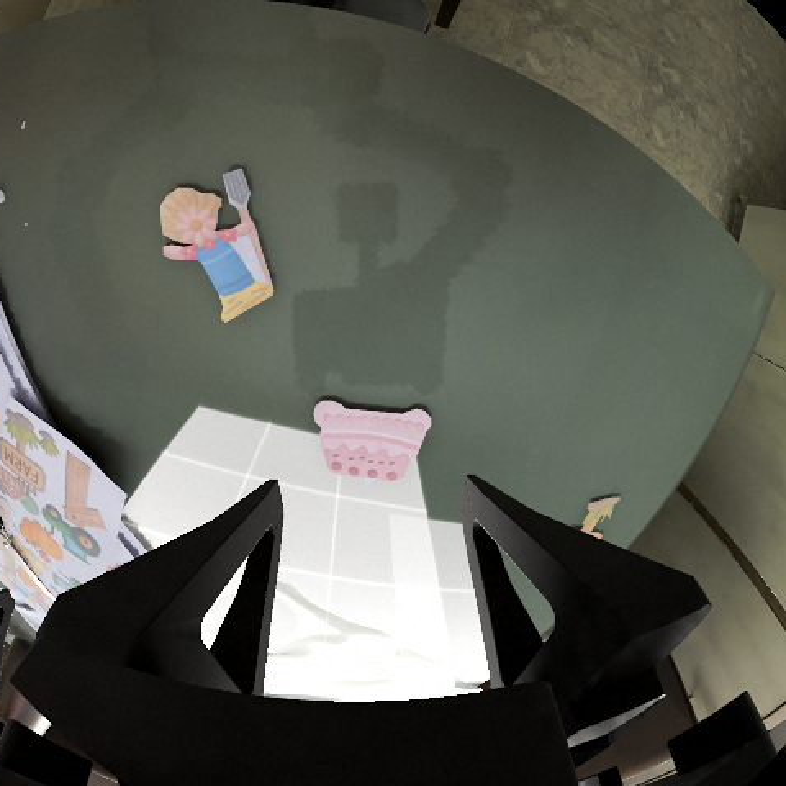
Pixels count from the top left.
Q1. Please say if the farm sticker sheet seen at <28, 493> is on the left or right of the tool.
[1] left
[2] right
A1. 1

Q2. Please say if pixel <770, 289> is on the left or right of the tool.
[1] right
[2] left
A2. 1

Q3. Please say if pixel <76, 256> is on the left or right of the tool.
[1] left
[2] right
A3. 1

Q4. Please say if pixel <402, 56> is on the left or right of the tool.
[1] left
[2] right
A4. 2

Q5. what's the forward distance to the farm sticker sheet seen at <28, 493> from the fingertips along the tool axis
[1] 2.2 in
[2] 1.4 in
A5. 2

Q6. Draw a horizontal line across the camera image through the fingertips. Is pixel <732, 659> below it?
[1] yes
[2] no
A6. 1

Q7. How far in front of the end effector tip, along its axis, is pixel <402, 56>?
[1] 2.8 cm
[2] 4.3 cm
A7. 2

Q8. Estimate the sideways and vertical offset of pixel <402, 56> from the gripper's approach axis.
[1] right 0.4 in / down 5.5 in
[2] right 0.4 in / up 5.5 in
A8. 2

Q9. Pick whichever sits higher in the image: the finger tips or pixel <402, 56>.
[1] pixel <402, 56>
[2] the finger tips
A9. 1

